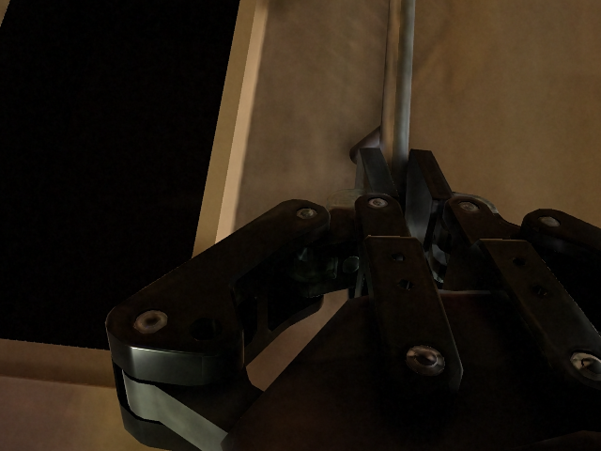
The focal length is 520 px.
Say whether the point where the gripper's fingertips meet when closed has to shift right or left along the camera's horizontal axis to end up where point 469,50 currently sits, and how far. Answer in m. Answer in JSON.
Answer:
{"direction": "right", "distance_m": 0.051}

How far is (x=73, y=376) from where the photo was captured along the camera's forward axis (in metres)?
0.330

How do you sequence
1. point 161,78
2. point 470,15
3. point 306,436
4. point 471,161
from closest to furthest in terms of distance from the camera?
1. point 306,436
2. point 471,161
3. point 470,15
4. point 161,78

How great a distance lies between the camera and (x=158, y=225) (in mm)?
839

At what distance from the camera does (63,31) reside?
0.850 meters

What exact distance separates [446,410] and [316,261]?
56 mm

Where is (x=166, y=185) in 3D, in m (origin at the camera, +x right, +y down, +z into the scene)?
(-0.221, -0.066, 0.862)

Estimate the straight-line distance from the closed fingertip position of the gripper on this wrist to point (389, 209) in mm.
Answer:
51

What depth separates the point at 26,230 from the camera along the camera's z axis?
0.805m

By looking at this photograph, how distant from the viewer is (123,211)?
0.846 meters

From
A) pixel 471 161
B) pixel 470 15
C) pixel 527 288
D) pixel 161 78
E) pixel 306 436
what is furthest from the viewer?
pixel 161 78

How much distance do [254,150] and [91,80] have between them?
0.857m

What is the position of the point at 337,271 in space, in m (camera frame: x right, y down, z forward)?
(0.009, 0.011, 0.127)

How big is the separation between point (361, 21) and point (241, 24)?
0.225 metres

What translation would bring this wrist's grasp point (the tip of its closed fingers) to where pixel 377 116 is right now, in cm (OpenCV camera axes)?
(0.2, -2.9, 3.9)

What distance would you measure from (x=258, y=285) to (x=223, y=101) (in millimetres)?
313

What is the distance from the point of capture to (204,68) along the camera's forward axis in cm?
94.0

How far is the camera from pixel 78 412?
0.307 m

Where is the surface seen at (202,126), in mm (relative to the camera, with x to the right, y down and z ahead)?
(-169, -171, 900)

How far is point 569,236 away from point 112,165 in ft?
2.789

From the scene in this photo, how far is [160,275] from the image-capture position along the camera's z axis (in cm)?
81.1

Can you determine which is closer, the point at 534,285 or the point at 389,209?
the point at 534,285

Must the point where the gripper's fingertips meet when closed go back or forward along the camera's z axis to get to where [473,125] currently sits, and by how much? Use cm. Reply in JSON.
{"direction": "forward", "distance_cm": 6.0}

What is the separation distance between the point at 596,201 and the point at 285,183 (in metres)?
0.168

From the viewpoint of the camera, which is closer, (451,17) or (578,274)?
(578,274)

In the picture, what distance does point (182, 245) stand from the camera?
2.715 feet

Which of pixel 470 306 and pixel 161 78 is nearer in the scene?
pixel 470 306
